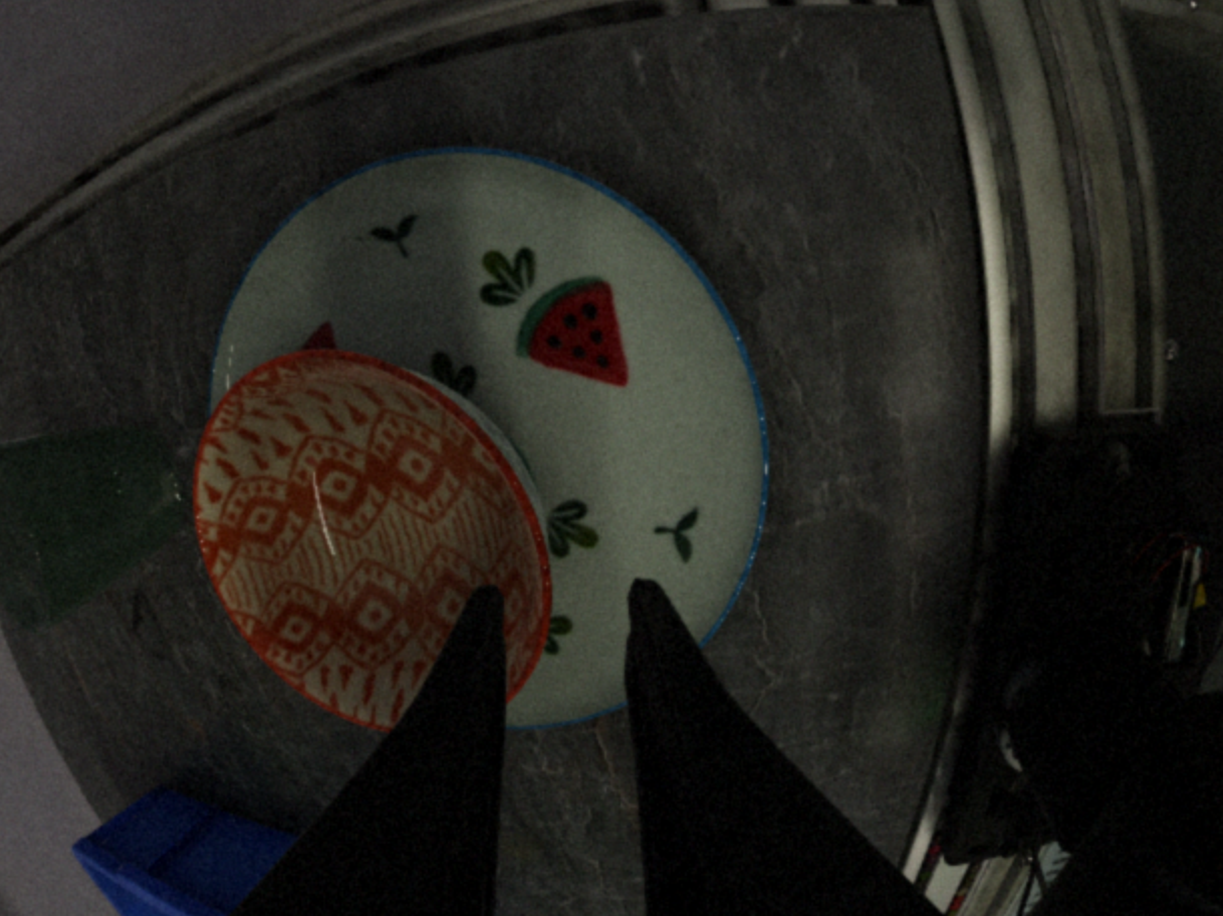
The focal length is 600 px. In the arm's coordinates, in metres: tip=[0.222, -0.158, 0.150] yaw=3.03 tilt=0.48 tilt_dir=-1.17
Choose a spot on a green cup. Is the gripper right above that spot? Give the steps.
Green cup: at (121, 483)
Where the gripper would land: (627, 467)
Offset right in the image ≈ -0.205 m
Offset up in the image ≈ -0.011 m
Image right, in the arm's axes = (cos(yaw), sin(yaw)) = (cos(3.03), sin(3.03)) = (-0.994, 0.111)
Image up, in the arm's axes = (-sin(yaw), cos(yaw)) = (-0.111, -0.994)
Move = offset right × image right + offset up × image up = -0.205 × (-0.994, 0.111) + (-0.011) × (-0.111, -0.994) = (0.205, -0.012) m
Target = tip + move = (0.222, -0.158) + (0.205, -0.012) = (0.427, -0.170) m
Distance to move = √(0.205² + (-0.012)²) = 0.205 m
Lined up (within 0.02 m)? 0.205 ≥ 0.02, so no
